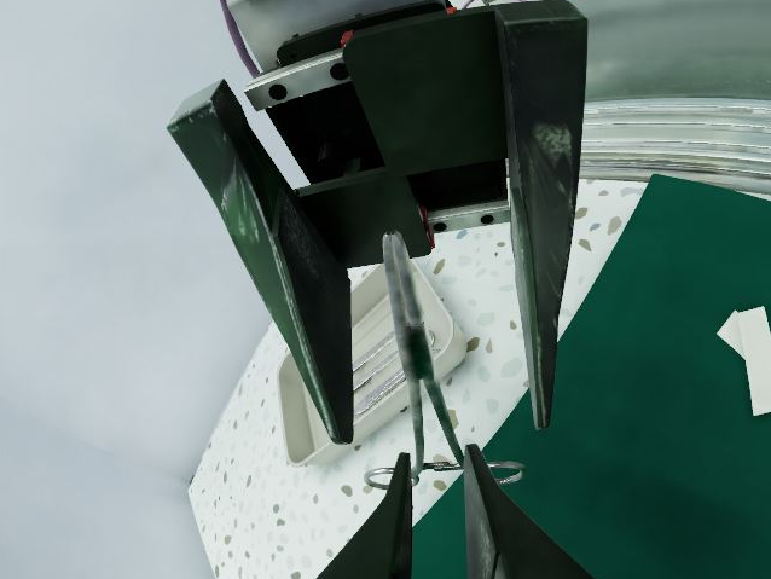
The horizontal offset in the image from the tool tip to the white strip seen at [767, 403] is 20.9 cm right.
The camera's distance to the white strip seen at [767, 403] comes out to 14.7 cm.
